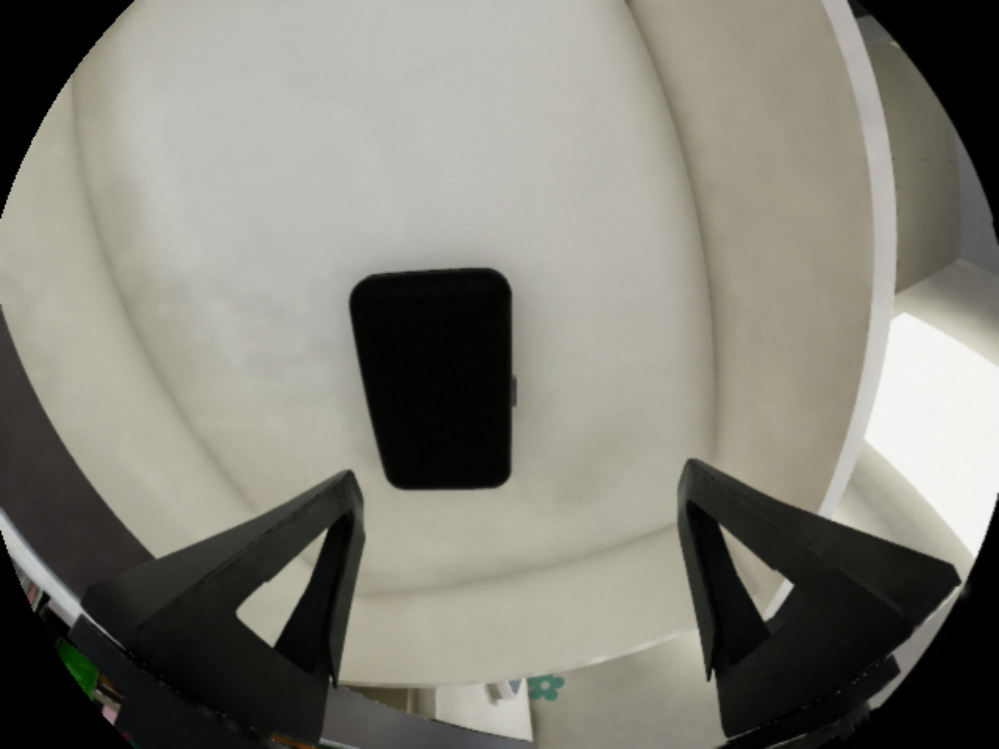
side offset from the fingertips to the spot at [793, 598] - Right: 11in.
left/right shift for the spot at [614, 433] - Right: 2in.
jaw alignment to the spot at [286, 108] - Left: 4in, then up: 5in.
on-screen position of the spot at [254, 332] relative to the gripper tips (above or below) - Above.
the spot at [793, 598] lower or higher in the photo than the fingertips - Lower.
